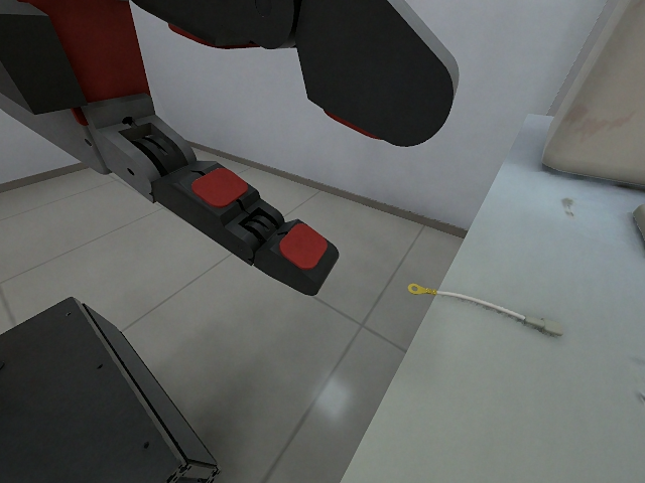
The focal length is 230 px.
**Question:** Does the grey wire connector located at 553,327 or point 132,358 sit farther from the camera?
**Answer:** Point 132,358

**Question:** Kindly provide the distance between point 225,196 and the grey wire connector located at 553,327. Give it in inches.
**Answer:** Roughly 8.2 inches

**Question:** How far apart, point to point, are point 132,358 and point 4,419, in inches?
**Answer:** Roughly 7.0 inches

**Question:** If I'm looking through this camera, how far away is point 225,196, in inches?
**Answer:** Roughly 6.5 inches

